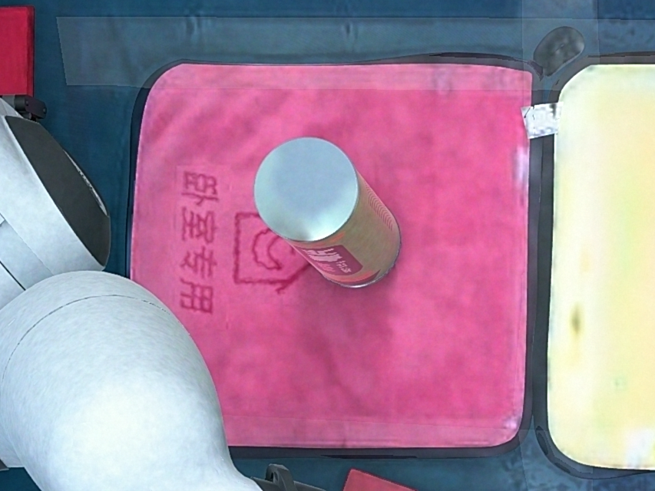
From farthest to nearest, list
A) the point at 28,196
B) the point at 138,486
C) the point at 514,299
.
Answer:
the point at 514,299 > the point at 28,196 > the point at 138,486

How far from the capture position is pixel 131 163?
183.3cm

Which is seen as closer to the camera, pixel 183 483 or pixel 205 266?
pixel 183 483

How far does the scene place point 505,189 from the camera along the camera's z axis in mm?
1795

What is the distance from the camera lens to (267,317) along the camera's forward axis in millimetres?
1805

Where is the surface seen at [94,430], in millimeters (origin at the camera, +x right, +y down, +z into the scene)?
(-114, 91, 1229)

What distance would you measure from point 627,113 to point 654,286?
12.6cm

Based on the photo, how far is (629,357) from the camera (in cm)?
176.1

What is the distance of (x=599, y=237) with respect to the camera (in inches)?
70.01

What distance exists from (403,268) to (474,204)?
6.9cm

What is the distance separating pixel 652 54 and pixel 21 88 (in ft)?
1.509

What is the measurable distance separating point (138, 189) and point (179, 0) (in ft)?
0.480

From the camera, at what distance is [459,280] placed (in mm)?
1790

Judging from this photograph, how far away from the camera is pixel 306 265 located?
5.932ft

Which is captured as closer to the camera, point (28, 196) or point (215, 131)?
point (28, 196)

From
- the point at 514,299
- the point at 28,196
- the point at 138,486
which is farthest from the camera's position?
the point at 514,299

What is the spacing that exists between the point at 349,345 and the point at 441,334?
0.066 metres

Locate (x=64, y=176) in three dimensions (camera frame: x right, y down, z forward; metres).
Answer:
(-0.161, -0.042, 1.540)

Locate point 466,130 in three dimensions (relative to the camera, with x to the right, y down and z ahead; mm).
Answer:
(100, -82, 1806)

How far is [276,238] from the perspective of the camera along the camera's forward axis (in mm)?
1815

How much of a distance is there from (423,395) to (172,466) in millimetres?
561

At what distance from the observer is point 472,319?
70.21 inches

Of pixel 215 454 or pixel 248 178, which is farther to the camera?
pixel 248 178
